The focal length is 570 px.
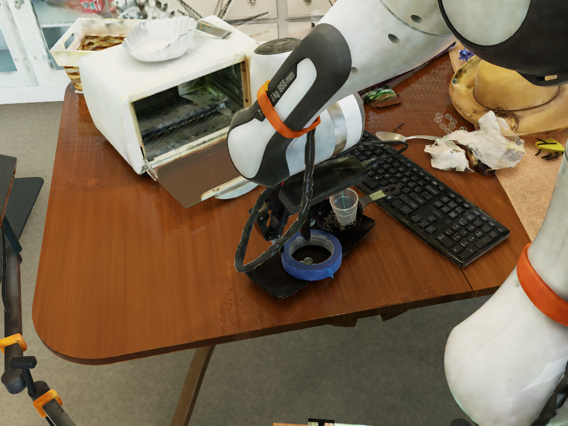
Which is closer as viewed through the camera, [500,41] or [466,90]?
[500,41]

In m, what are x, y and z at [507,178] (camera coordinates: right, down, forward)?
(0.472, -0.073, 1.200)

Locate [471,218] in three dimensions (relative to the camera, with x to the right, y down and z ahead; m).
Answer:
(0.358, 0.010, 1.087)

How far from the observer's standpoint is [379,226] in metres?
1.11

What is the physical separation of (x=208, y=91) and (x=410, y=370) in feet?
3.34

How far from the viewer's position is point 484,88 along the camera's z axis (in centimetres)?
131.9

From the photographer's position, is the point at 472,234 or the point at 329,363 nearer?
the point at 472,234

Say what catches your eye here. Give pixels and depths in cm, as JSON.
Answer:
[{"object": "blue tape roll", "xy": [324, 241], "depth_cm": 104.0}, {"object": "crumpled whitish sheet", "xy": [500, 150], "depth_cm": 121.0}, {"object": "green brown packet", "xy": [374, 100], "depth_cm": 141.7}, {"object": "white crumpled paper", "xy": [445, 161], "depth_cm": 122.7}, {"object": "white bowl", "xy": [151, 45], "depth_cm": 125.7}]

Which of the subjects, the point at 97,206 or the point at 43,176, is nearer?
the point at 97,206

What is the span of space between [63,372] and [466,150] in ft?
4.48

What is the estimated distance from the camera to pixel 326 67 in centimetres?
52.7

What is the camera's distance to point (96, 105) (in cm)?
123.2

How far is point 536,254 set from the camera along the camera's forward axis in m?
0.45

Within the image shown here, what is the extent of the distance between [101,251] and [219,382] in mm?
798

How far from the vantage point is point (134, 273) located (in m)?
1.04

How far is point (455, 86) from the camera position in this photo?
1418 mm

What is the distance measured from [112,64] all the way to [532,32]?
40.78 inches

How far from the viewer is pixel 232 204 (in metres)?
1.17
